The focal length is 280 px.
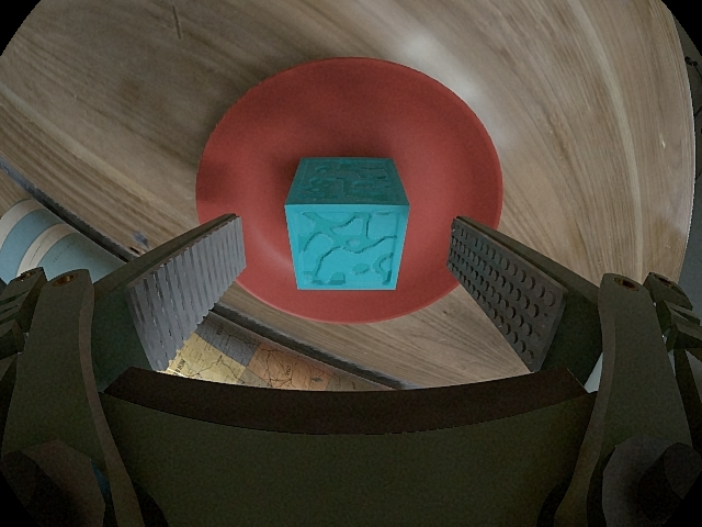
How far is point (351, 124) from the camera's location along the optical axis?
0.440 ft

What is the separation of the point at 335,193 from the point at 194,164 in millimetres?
100

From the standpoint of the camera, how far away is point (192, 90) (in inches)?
4.58

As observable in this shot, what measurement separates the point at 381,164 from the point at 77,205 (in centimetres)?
25.2

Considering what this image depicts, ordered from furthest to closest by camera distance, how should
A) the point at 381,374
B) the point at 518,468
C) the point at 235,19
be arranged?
the point at 381,374 > the point at 235,19 > the point at 518,468

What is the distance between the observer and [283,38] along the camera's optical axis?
104mm

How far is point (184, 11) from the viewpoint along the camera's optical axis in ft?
0.276

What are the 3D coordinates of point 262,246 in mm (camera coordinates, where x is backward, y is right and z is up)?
(-184, -60, 12)

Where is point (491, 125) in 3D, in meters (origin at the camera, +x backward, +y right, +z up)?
(-0.133, 0.081, 0.079)

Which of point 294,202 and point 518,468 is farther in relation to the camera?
point 294,202

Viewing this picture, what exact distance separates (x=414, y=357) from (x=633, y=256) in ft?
0.955

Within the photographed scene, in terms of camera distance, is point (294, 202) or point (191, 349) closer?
point (294, 202)

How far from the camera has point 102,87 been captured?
101mm

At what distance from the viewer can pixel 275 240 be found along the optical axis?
18.5 cm

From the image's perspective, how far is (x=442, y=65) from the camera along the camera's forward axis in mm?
113

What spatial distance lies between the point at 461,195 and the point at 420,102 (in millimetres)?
63

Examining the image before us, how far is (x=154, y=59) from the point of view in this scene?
3.90 inches

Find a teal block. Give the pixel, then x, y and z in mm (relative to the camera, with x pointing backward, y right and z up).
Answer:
[352, 197], at (-115, 1, 28)
